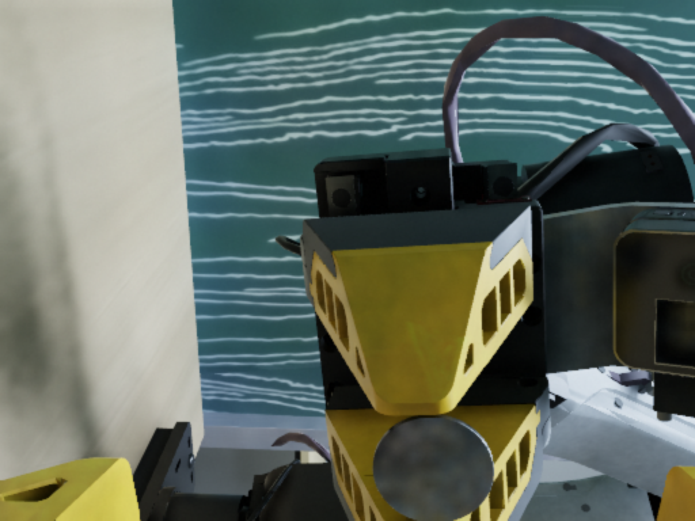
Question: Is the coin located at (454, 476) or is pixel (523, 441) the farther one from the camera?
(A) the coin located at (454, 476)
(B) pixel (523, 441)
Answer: (B)

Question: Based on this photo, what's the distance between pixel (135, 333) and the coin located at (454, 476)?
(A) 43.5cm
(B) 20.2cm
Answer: (A)

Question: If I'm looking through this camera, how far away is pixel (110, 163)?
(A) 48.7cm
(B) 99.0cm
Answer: (A)

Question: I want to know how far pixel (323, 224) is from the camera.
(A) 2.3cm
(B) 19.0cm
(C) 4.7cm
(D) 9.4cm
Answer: (B)

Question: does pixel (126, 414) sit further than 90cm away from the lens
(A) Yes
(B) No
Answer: (B)

